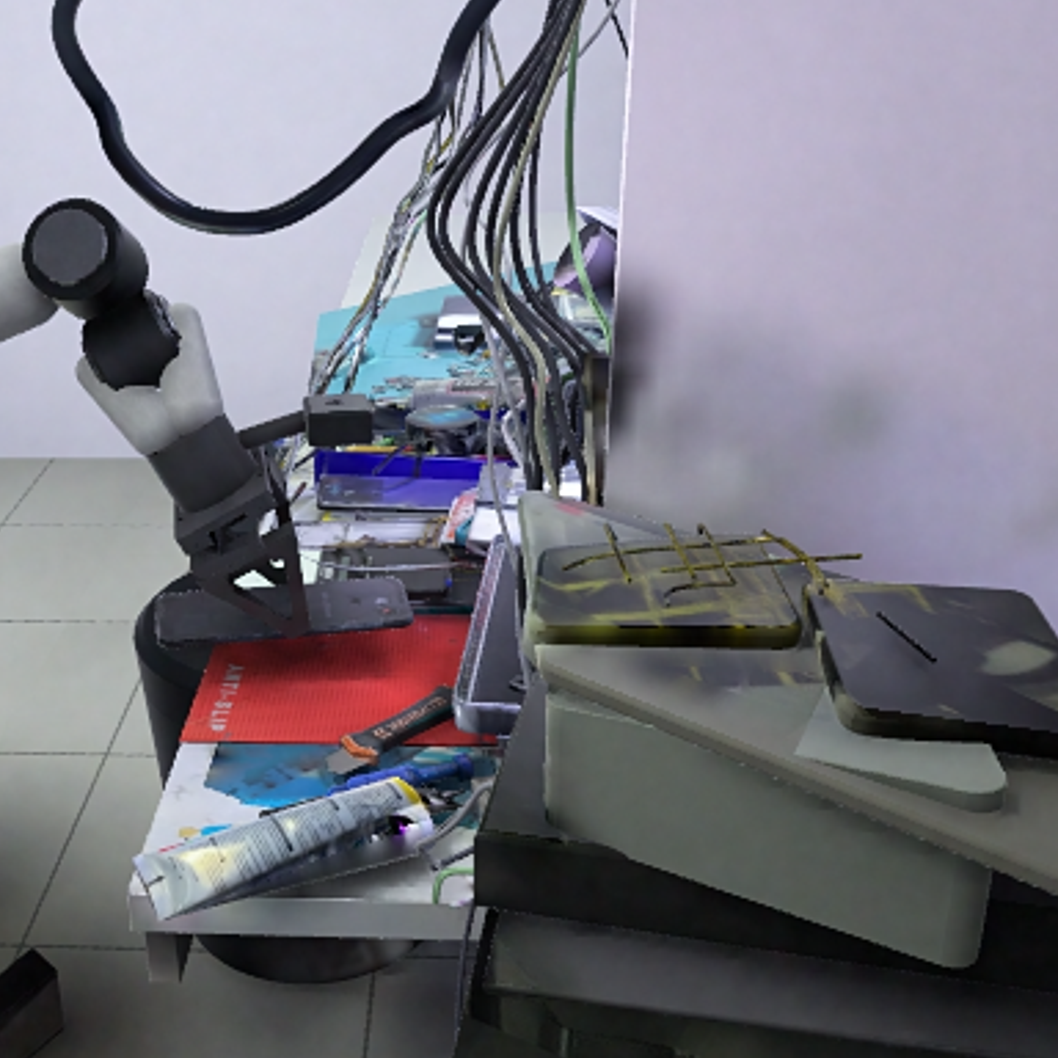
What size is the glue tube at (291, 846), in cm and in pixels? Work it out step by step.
Real span ≈ 14.8 cm
Edge pixels: (143, 887), (426, 810)
Apparent span = √((426 - 143)² + (887 - 810)²) = 293 px
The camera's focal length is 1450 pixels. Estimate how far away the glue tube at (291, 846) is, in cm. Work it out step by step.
Depth = focal length × real span / apparent span = 1450 × 14.8 / 293 = 73.2 cm
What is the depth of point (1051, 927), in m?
0.48
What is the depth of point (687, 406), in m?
0.61
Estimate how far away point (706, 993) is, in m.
0.50
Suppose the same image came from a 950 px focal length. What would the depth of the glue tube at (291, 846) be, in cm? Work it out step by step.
Depth = focal length × real span / apparent span = 950 × 14.8 / 293 = 48.0 cm
